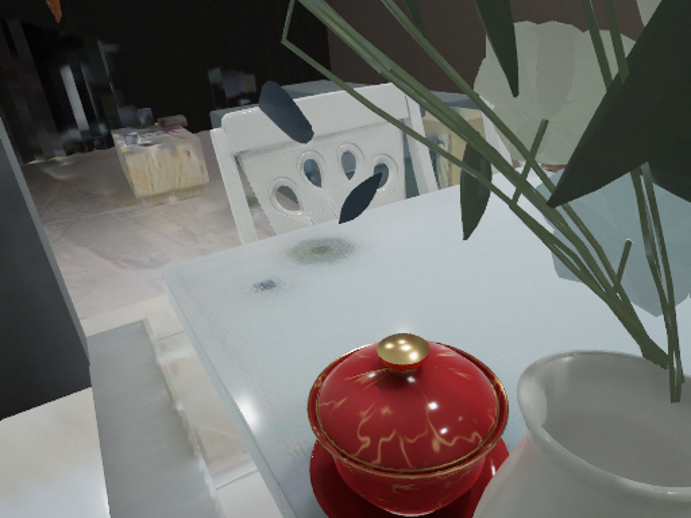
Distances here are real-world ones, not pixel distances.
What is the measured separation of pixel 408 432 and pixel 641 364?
0.382 feet

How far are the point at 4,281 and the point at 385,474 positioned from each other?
61.23 inches

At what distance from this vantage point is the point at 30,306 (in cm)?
147.5

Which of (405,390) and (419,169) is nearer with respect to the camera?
(405,390)

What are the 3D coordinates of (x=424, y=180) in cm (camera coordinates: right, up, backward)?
(14.3, 14.3, -89.4)

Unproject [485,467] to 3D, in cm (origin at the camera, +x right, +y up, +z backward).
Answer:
(8.3, -12.4, -29.3)

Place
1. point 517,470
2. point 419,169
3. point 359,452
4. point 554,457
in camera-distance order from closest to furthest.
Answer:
point 554,457, point 517,470, point 359,452, point 419,169

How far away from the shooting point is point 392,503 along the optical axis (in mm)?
250

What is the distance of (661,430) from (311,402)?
0.573ft

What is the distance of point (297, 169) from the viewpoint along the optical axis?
806 mm

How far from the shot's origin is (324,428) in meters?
0.258

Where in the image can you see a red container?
(390, 420)

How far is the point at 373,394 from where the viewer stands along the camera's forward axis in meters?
0.253

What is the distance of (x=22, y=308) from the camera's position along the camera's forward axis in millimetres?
1465

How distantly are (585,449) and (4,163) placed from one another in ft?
5.122

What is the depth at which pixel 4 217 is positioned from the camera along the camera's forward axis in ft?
4.486

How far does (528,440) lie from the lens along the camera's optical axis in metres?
0.143

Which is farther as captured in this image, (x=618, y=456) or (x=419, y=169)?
(x=419, y=169)
